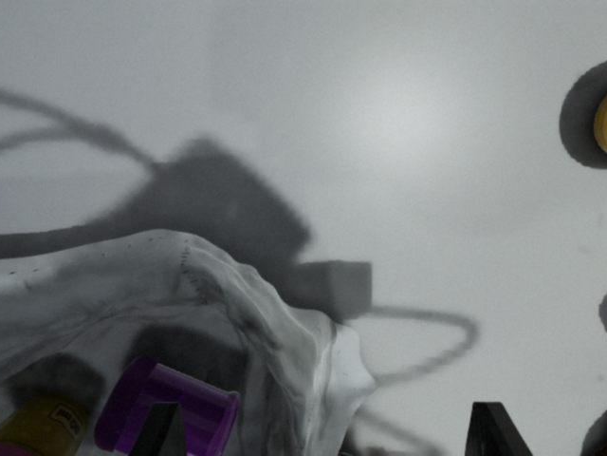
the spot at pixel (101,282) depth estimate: 17 cm
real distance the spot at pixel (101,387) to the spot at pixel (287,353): 13 cm
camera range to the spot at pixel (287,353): 17 cm
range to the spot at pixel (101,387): 24 cm
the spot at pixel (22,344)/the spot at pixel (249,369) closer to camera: The spot at pixel (22,344)
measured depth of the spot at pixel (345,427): 24 cm
